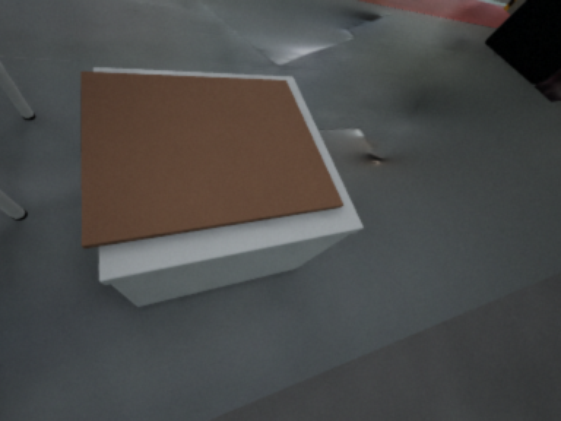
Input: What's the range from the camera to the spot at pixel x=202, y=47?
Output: 1532 millimetres
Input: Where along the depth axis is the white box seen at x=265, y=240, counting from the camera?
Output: 584 millimetres
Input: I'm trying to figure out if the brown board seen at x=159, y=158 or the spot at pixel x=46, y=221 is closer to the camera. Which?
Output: the brown board seen at x=159, y=158
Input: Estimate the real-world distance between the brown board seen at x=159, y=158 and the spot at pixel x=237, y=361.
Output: 706 millimetres
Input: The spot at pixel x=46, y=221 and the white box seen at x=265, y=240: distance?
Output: 830 millimetres
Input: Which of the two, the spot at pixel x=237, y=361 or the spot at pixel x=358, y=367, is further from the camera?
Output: the spot at pixel x=358, y=367
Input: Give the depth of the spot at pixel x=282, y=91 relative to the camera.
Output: 828 millimetres
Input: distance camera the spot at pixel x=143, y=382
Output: 721 millimetres
